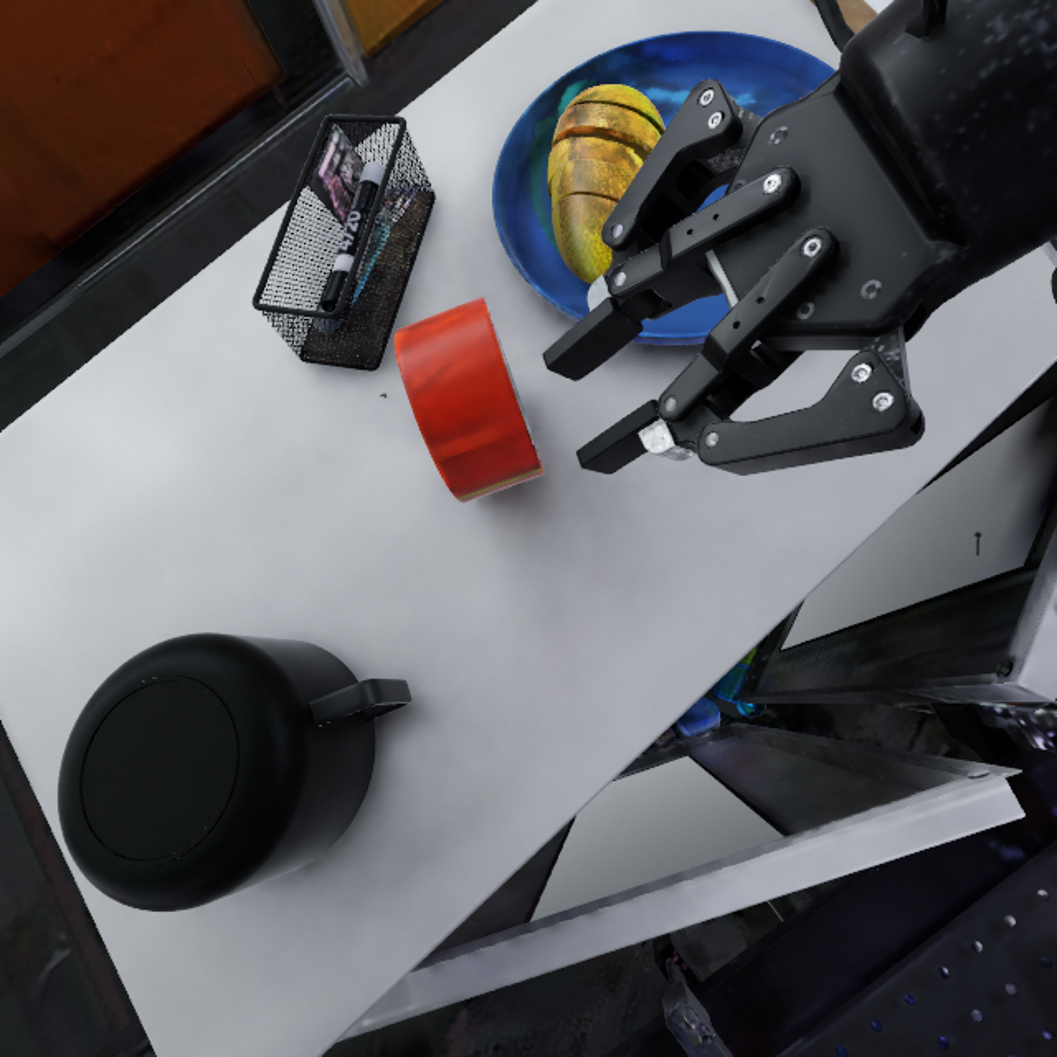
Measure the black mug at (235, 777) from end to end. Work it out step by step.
Actual size ≈ 13.6 cm
Edges: (86, 704), (344, 831)
Size in pixels = sqrt((344 - 86)^2 + (831 - 704)^2) = 288 px
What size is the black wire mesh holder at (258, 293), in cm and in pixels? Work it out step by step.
Actual size ≈ 16.7 cm
Edges: (305, 363), (390, 115)
Size in pixels = sqrt((390 - 305)^2 + (363 - 115)^2) = 262 px
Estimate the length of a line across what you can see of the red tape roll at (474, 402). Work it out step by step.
Actual size ≈ 9.2 cm
Edges: (434, 315), (497, 490)
Size in pixels = sqrt((497 - 434)^2 + (490 - 315)^2) = 186 px
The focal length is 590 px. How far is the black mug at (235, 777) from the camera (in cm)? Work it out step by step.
Distance = focal length * actual size / size in pixels = 590 * 13.6 / 288 = 27.9 cm
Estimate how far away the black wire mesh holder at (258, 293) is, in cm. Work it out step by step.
Distance = focal length * actual size / size in pixels = 590 * 16.7 / 262 = 37.6 cm
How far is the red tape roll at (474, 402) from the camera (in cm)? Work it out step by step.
Distance = focal length * actual size / size in pixels = 590 * 9.2 / 186 = 29.2 cm
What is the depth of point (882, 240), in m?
0.16
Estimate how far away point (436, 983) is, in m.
0.35
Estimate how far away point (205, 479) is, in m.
0.40
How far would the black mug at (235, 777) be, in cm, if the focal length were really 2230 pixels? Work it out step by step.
Distance = focal length * actual size / size in pixels = 2230 * 13.6 / 288 = 105.3 cm
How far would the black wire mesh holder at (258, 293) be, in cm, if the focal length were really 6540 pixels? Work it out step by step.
Distance = focal length * actual size / size in pixels = 6540 * 16.7 / 262 = 416.9 cm
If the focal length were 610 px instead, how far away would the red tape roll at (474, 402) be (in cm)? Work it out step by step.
Distance = focal length * actual size / size in pixels = 610 * 9.2 / 186 = 30.2 cm
